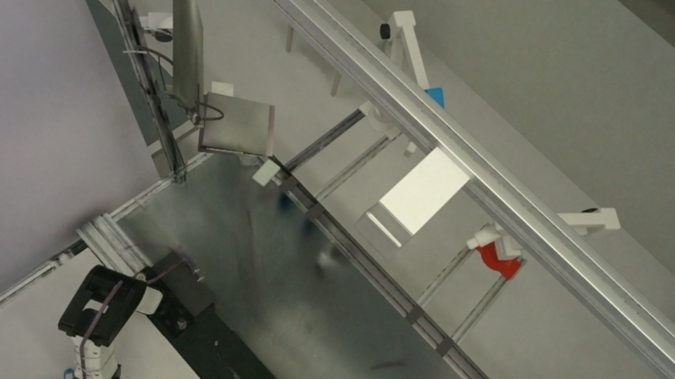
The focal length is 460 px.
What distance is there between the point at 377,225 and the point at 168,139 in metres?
1.016

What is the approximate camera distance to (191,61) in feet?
2.766

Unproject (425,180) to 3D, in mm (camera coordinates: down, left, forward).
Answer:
(-8, -75, 390)

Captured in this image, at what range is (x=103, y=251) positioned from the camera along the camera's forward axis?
1.276 metres

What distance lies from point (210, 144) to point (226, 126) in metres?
0.057

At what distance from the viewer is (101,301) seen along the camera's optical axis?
852mm

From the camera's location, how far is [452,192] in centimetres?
38.9

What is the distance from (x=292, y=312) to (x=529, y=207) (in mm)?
994

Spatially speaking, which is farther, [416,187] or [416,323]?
[416,323]

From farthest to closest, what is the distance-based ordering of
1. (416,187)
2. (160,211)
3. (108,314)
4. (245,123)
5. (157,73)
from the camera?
(157,73) → (160,211) → (245,123) → (108,314) → (416,187)

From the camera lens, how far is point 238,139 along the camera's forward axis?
41.16 inches

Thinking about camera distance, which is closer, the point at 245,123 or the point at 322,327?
the point at 245,123

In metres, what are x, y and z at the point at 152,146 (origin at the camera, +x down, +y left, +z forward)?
(-0.129, 0.552, 1.409)

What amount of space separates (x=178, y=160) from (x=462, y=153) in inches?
43.91

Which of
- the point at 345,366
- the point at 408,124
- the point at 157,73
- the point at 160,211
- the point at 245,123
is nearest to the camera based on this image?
the point at 408,124

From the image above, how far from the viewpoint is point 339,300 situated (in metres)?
1.321

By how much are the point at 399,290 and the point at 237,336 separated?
18.89 inches

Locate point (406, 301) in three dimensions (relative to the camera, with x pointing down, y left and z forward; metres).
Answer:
(0.333, -0.206, 1.355)

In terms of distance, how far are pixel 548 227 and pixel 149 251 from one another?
1144 mm

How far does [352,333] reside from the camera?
1.291 metres

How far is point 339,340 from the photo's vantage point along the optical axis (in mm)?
1278

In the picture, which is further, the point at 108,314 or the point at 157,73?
the point at 157,73

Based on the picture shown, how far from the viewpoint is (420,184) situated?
1.276 ft
